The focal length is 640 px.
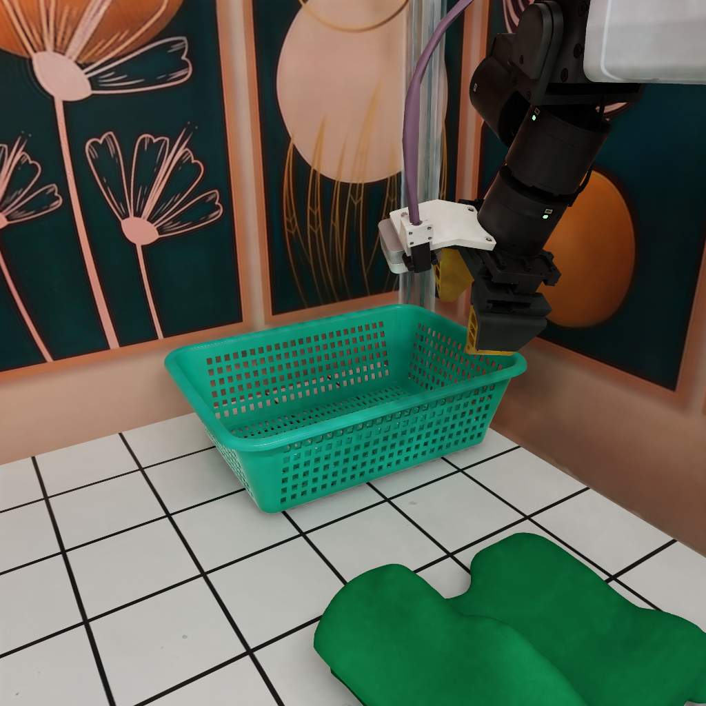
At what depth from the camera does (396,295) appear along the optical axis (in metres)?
0.967

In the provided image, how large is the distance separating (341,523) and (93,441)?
34.6 centimetres

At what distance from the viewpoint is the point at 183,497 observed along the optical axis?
2.211ft

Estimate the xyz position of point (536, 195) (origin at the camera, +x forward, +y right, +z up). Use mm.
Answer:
(461, 132, 114)

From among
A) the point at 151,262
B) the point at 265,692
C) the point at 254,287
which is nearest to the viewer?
the point at 265,692

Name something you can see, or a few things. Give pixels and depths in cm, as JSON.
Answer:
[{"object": "teal plastic basket", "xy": [183, 364], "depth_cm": 75.8}]

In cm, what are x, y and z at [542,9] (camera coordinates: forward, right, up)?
(37.4, 11.1, 20.1)

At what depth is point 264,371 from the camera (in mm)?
886

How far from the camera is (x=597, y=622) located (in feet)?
1.532

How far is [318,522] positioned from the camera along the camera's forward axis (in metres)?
0.633

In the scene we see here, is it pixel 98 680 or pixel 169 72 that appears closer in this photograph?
pixel 98 680

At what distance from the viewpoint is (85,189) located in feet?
2.263

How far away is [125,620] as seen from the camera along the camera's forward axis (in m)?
0.521

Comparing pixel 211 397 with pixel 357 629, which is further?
pixel 211 397

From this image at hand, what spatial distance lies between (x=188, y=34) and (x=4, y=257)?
12.17 inches

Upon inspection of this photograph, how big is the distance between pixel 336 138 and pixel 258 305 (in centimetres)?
23.9

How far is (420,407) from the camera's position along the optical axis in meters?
0.658

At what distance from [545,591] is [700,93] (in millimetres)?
448
